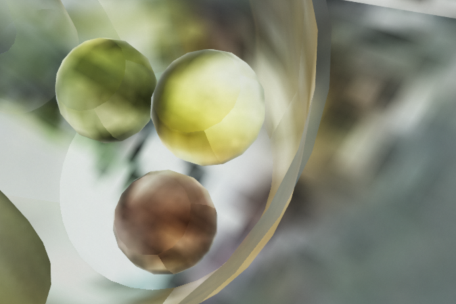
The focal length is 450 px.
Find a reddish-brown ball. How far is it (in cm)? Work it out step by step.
Pixel: (177, 232)
Opposite edges: (128, 185), (202, 259)
Apparent size = √((202 - 128)² + (259 - 185)²) = 105 px
Actual size ≈ 3.4 cm
Distance = focal length · actual size / apparent size = 450 · 3.4 / 105 = 14.6 cm
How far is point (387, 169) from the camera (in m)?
0.151
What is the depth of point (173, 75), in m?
0.143
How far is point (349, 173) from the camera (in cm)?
15.6
